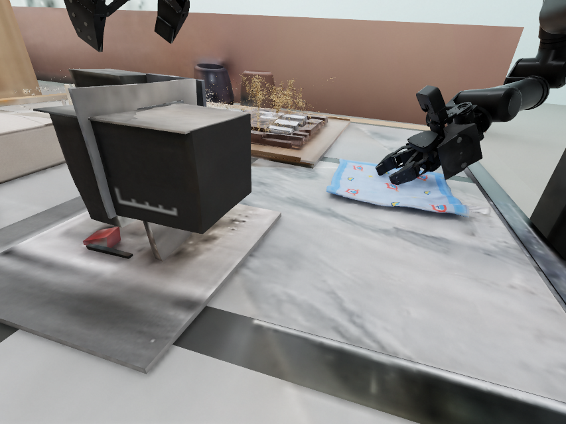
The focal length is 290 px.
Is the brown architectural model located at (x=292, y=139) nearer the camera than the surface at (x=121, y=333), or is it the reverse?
the surface at (x=121, y=333)

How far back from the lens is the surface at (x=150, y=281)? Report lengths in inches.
13 in

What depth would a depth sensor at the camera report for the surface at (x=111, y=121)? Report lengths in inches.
10 in

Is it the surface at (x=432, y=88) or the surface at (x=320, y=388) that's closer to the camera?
the surface at (x=320, y=388)

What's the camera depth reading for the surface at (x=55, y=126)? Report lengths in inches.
11 in

